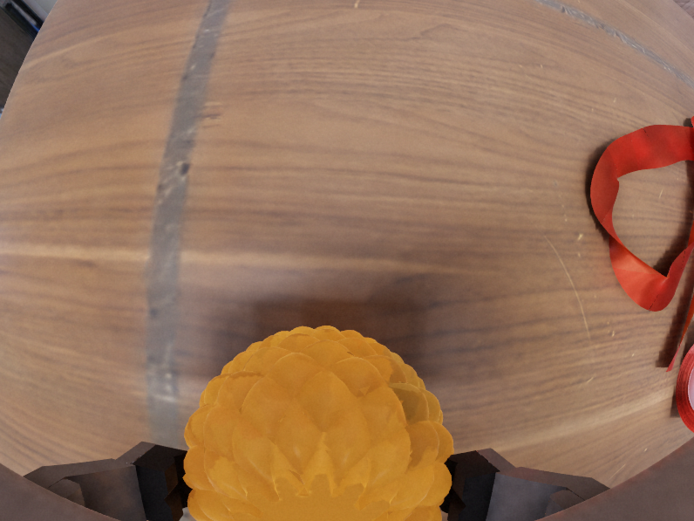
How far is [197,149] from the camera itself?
0.163 meters

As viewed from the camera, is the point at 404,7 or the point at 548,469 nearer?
the point at 548,469

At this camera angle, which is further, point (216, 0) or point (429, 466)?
point (216, 0)

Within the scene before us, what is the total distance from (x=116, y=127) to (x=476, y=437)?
28.8 cm

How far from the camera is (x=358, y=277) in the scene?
0.533ft

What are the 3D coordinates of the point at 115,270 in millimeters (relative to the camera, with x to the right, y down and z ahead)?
(-131, 6, 154)

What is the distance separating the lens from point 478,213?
0.170 meters

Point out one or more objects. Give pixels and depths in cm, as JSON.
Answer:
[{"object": "yellow bumpy ornament", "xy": [303, 415], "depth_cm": 6.5}, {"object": "red ribbon", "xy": [685, 140], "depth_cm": 18.9}]

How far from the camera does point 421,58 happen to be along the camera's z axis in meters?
0.178

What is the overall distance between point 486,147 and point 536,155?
0.038 metres

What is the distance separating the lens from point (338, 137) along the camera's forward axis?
6.64 inches

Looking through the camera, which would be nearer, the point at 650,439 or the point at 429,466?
the point at 429,466

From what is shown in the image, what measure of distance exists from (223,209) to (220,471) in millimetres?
131

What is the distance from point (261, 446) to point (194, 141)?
16.3 centimetres

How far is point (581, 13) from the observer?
20.1cm

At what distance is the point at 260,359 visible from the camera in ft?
0.270

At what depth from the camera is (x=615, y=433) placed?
0.165 meters

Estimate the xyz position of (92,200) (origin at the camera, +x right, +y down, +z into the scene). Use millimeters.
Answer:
(-155, -37, 156)
